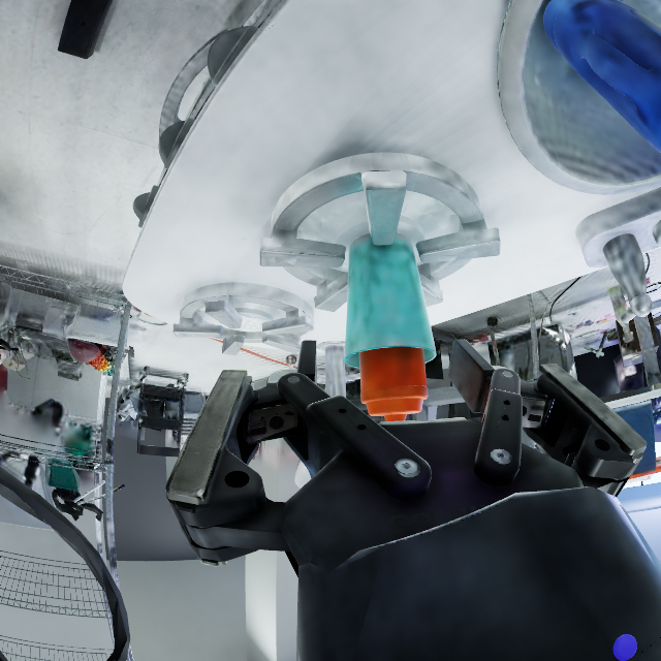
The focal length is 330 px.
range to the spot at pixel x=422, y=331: 156 mm
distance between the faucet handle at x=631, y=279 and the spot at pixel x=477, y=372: 140 mm
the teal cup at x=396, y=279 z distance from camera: 163 mm
